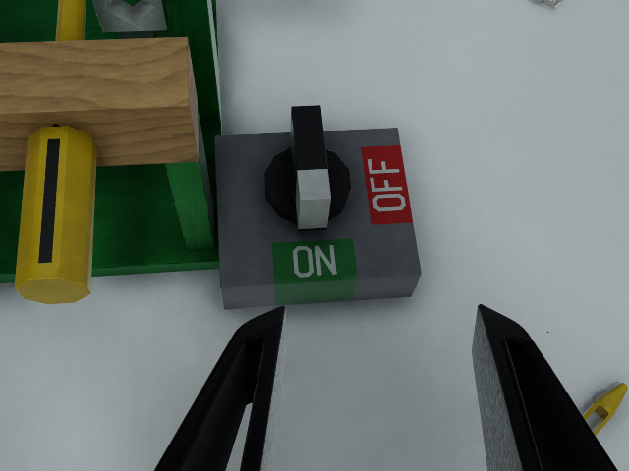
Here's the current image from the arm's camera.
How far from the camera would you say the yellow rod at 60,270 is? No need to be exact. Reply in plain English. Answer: In camera coordinates, the yellow rod at 60,270 has a depth of 18 centimeters.
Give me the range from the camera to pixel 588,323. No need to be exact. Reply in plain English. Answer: The depth of pixel 588,323 is 28 centimeters.
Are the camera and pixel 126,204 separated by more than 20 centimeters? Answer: yes
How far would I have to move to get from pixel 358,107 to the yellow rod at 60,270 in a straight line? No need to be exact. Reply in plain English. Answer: Going straight from pixel 358,107 to the yellow rod at 60,270 covers 17 centimeters.
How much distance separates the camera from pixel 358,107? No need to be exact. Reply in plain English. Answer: From the lens, pixel 358,107 is about 31 centimeters away.
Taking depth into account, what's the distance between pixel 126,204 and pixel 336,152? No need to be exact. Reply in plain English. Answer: The distance separating pixel 126,204 and pixel 336,152 is roughly 8 centimeters.
